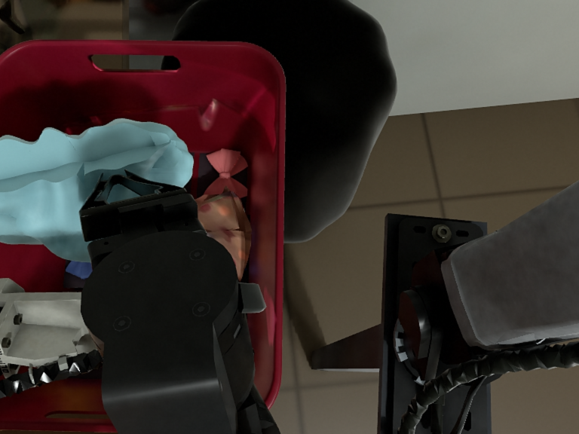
the spot at pixel x=319, y=67 depth (from camera): 28.8 inches
camera depth of the spot at pixel x=289, y=208: 40.2 inches
farther target (the spot at pixel x=243, y=366, the spot at pixel x=49, y=153): the spot at pixel x=49, y=153
the spot at pixel x=194, y=197 z-depth: 25.5 inches
